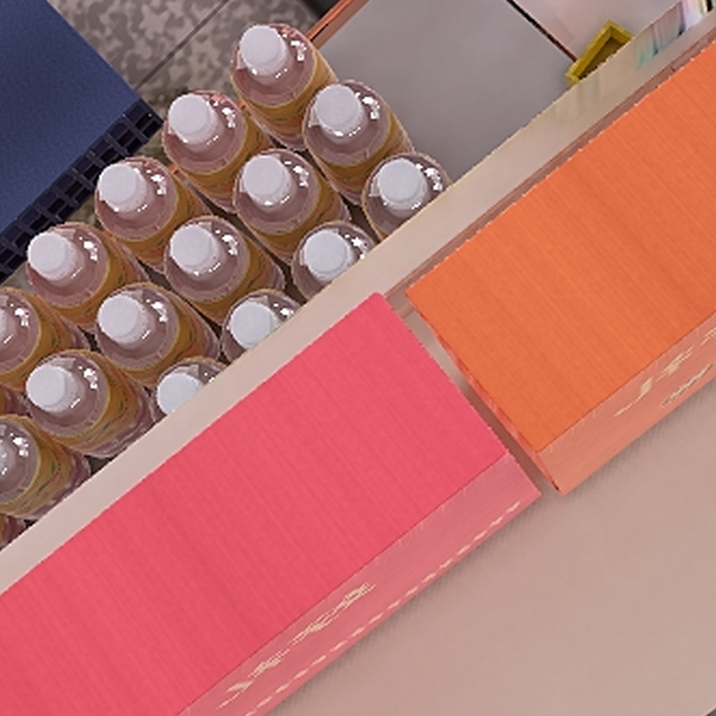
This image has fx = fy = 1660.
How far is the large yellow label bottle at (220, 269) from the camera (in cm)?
132.4
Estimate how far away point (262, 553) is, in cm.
87.1
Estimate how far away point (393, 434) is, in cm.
86.7
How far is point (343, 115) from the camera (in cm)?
127.8
